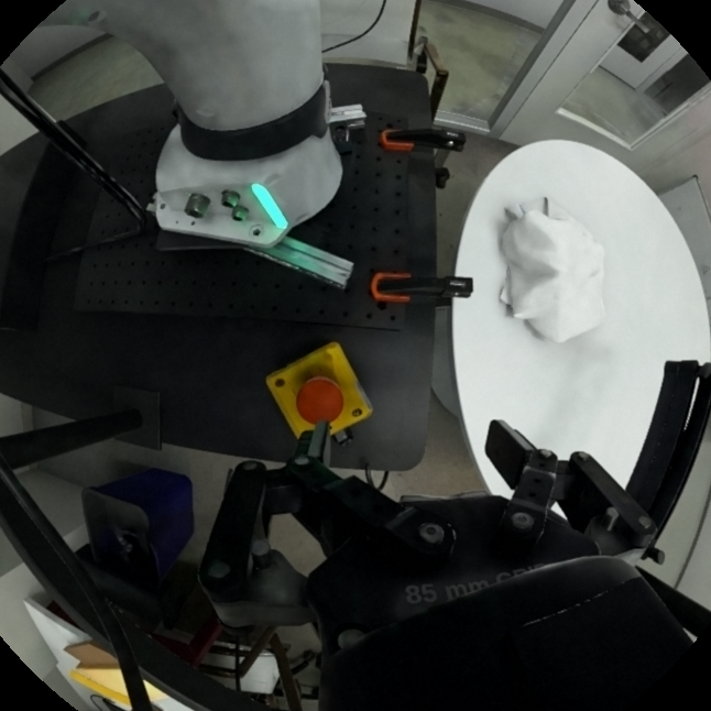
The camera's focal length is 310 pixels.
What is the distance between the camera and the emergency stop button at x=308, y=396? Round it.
23 cm

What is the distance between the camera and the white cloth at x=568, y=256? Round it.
35 cm

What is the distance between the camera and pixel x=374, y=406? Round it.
34 cm

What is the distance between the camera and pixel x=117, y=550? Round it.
75 cm

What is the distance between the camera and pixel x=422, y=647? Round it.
3 cm

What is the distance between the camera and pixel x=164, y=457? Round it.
106 cm

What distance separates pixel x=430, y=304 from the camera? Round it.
34 cm

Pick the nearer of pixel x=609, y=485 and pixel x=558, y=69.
Pixel x=609, y=485

